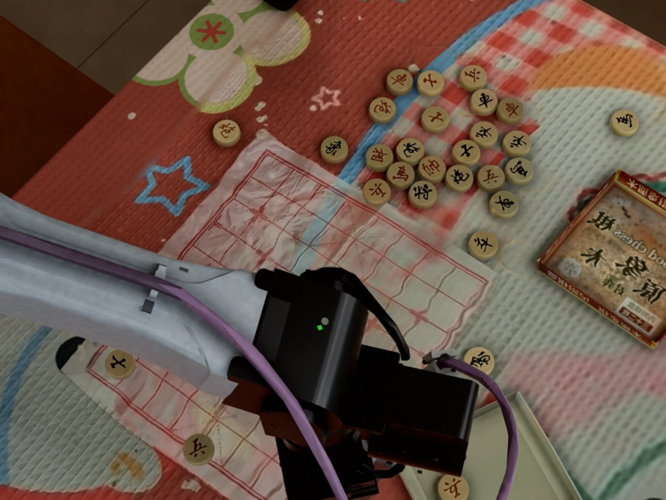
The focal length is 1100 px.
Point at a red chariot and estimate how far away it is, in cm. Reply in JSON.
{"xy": [399, 85], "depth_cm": 106.8}
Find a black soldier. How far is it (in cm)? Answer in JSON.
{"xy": [489, 137], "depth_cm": 104.0}
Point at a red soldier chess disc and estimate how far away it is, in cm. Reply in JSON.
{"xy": [198, 443], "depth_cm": 92.1}
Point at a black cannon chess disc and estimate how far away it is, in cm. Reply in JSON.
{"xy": [409, 146], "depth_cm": 103.9}
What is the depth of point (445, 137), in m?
1.054
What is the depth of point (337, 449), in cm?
71.2
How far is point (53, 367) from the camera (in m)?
0.965
